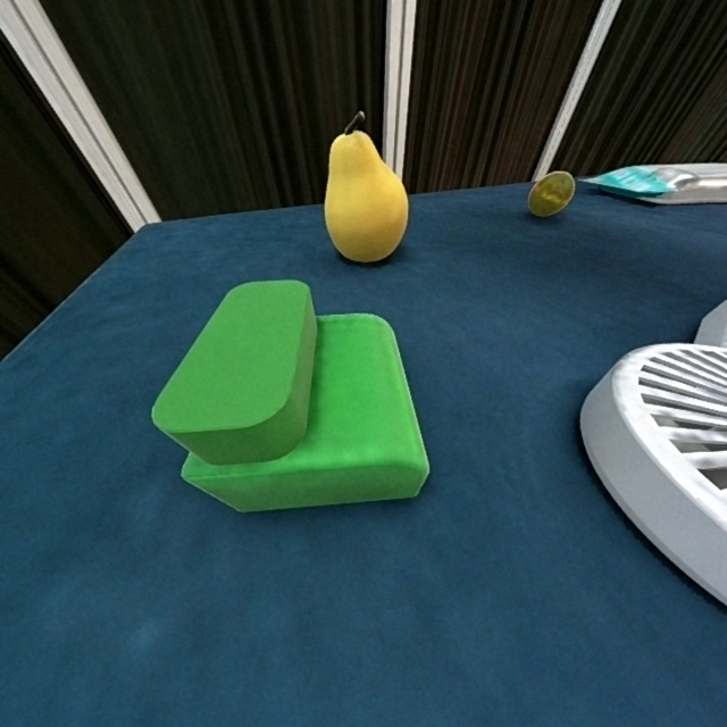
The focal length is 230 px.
Question: Check whether the yellow pear measures more than 4 inches from side to side. Yes or no?
Answer: No.

Question: Tell me the distance from the viewpoint to the yellow pear. Write numbers in words.
Answer: Seven inches.

Question: Would a 1.8 inches slot accommodate the green block widthwise? Yes or no?
Answer: No.

Question: What's the straight distance from the green block near (309,428) over to the yellow pear near (352,214)? Write numbers in words.
Answer: Seven inches.

